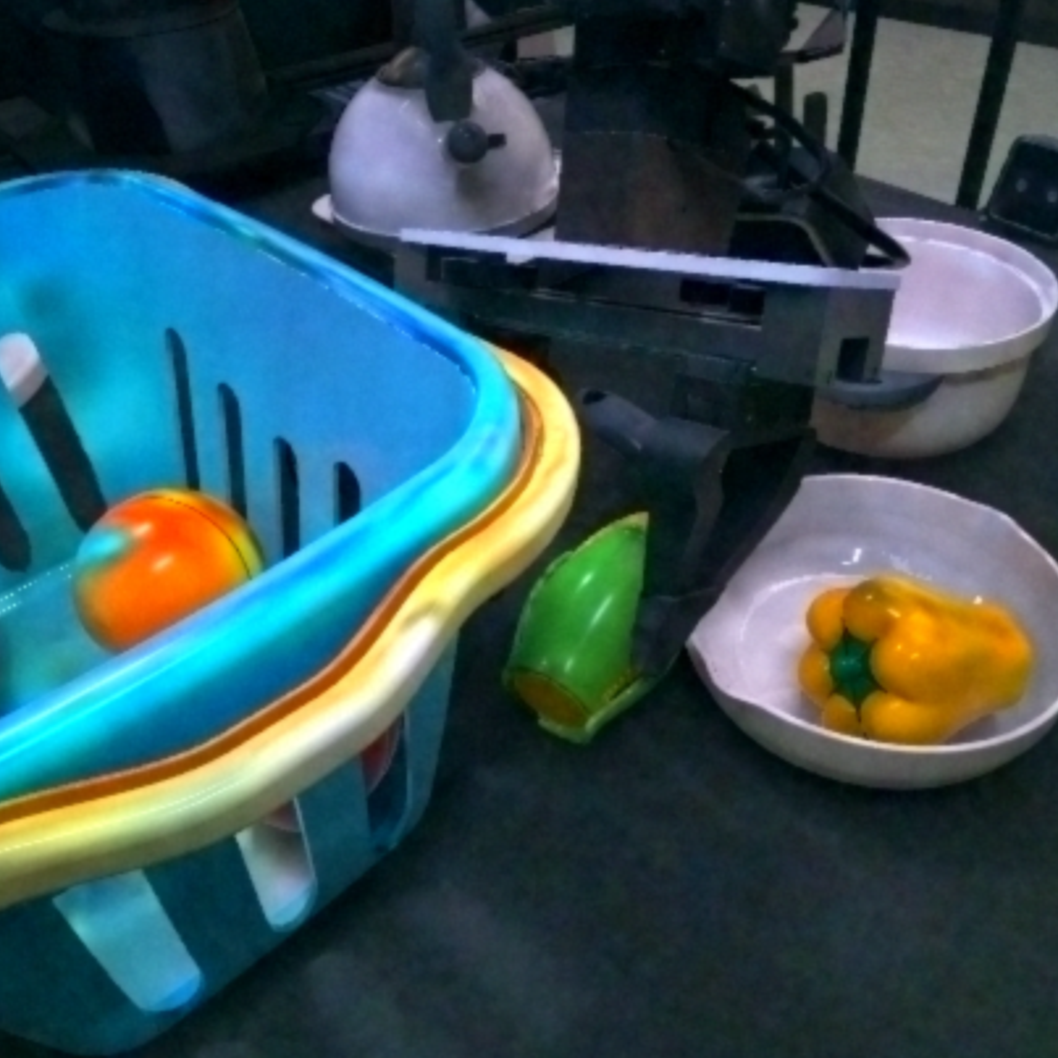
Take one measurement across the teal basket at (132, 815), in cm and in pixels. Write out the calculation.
Real size ≈ 24.6 cm
Opposite edges: (141, 171), (141, 1044)
Apparent size = 1044 - 171 = 873 px
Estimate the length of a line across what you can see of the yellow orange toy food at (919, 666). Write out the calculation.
Real size ≈ 5.1 cm
Opposite edges: (848, 652), (1025, 687)
Apparent size = sqrt((1025 - 848)^2 + (687 - 652)^2) = 180 px
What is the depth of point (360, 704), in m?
0.14
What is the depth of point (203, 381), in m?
0.31
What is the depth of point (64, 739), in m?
0.14
